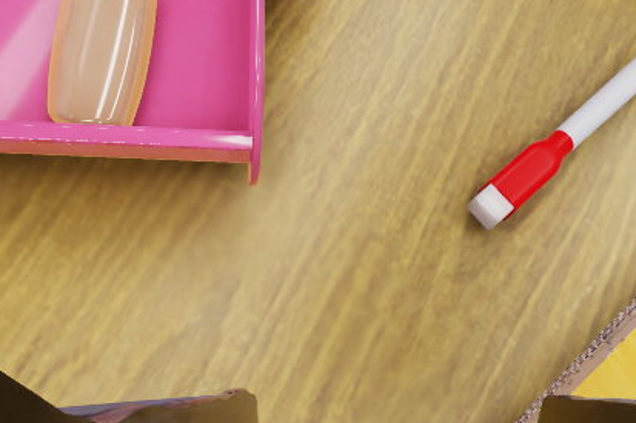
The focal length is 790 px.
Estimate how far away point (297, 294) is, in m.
0.247
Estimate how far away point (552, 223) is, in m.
0.266
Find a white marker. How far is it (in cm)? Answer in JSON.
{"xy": [585, 119], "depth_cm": 26.4}
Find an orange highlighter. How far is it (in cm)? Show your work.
Position in the image: (107, 40)
Endpoints: (58, 15), (153, 29)
Span in the image = sqrt((153 - 58)^2 + (29 - 15)^2) = 96 px
Actual span: about 2.6 cm
Distance = focal length * actual span / span in the image = 790 * 2.6 / 96 = 21.4 cm
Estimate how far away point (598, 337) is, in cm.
25.7
